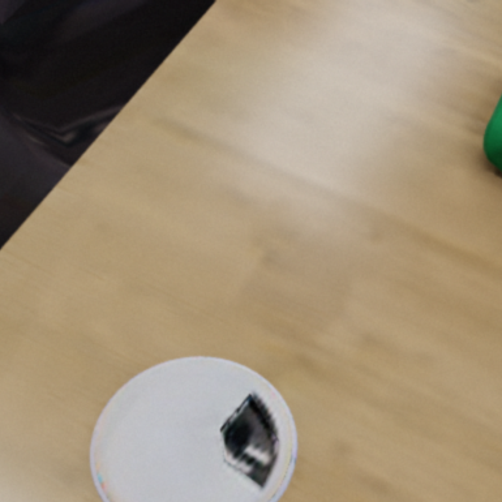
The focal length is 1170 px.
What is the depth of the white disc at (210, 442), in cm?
52.6
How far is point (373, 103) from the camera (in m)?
0.63
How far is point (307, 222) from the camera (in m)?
0.59
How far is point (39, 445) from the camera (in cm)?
53.4
